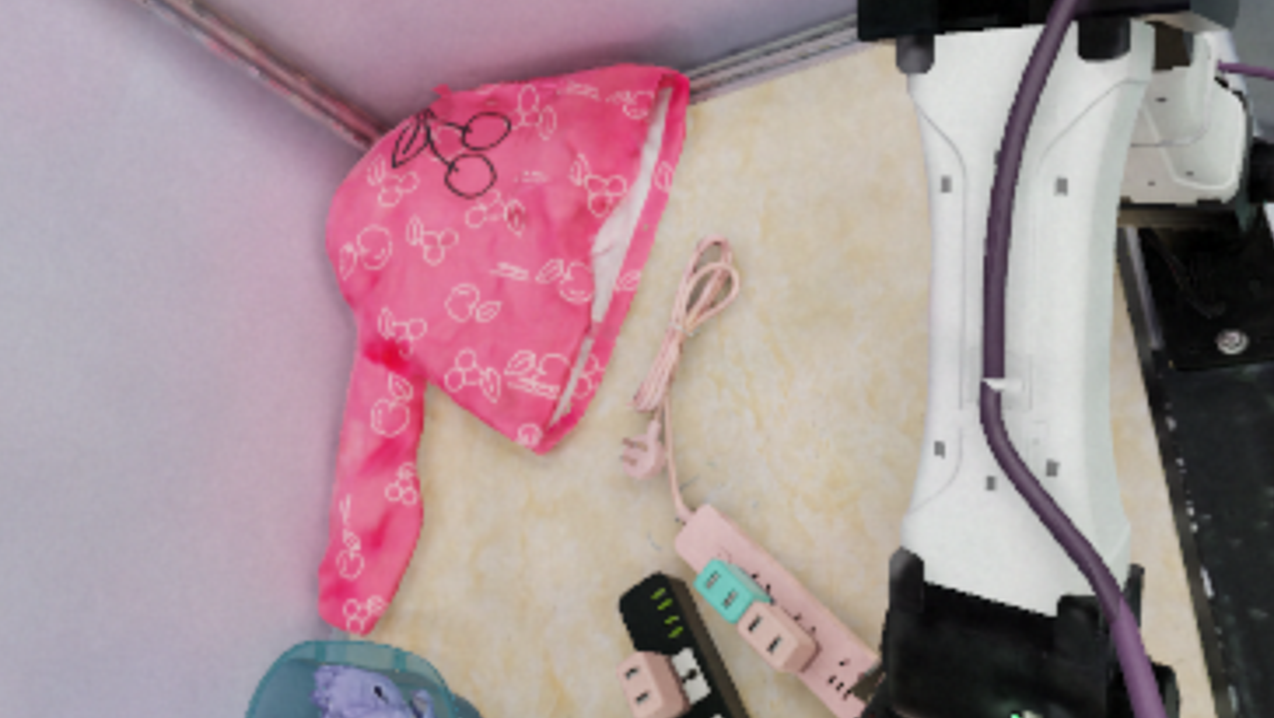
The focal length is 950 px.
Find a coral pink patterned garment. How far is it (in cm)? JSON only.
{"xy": [470, 218], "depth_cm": 97.1}
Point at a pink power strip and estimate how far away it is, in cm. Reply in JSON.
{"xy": [701, 537], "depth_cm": 72.6}
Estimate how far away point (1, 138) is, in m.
0.78
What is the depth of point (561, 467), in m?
0.86
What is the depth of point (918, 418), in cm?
69.4
